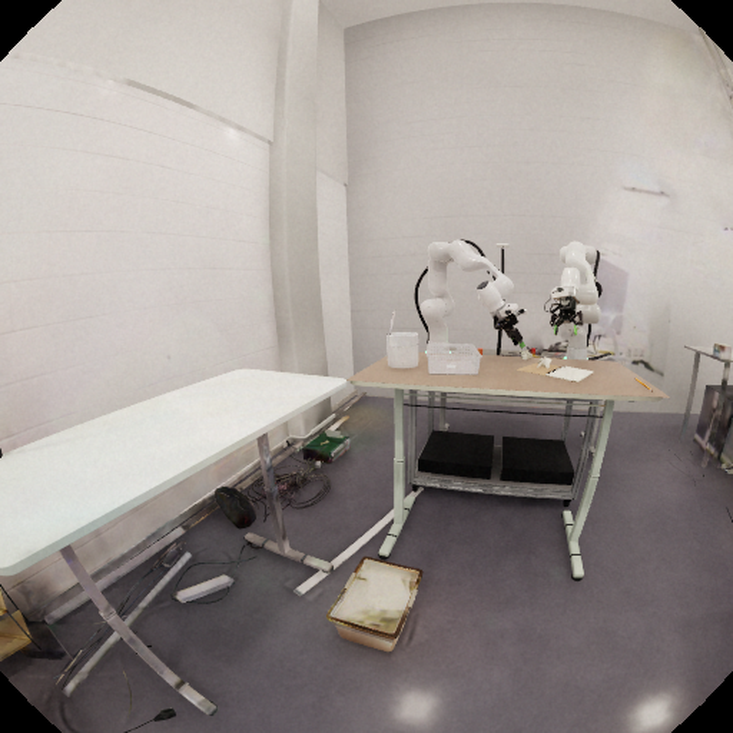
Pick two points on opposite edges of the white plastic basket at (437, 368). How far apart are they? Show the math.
Physical size ≈ 20.0 cm
Edges: (428, 359), (480, 359)
Size in the image = 480 - 428 = 52 px
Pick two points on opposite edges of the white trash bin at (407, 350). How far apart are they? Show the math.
Physical size ≈ 12.9 cm
Edges: (386, 338), (417, 338)
Size in the image = 417 - 386 = 31 px
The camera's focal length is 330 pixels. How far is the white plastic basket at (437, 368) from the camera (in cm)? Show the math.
Depth = focal length * physical size / size in the image = 330 * 20.0 / 52 = 126.9 cm
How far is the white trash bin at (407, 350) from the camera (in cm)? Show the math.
Depth = focal length * physical size / size in the image = 330 * 12.9 / 31 = 137.3 cm
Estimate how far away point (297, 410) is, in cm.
92.2
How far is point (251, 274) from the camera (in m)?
2.164
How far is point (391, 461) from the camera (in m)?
2.357
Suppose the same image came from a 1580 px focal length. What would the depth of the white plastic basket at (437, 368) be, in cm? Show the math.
Depth = focal length * physical size / size in the image = 1580 * 20.0 / 52 = 607.7 cm
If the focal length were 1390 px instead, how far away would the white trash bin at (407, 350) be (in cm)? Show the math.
Depth = focal length * physical size / size in the image = 1390 * 12.9 / 31 = 578.4 cm
